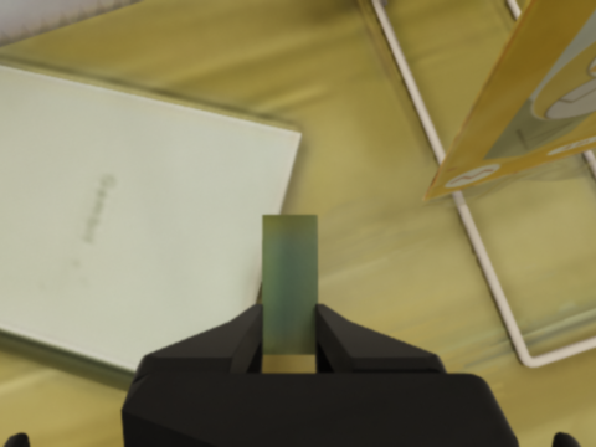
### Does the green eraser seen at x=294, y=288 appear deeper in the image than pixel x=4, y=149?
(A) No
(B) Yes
A

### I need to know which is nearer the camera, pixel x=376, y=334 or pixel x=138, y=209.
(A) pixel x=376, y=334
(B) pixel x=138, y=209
A

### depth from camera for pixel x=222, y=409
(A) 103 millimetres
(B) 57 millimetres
A

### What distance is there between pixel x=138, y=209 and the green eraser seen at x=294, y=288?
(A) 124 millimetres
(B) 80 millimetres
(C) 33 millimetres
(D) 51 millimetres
A

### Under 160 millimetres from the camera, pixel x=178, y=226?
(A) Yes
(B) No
B

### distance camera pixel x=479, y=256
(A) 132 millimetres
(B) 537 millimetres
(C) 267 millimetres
C

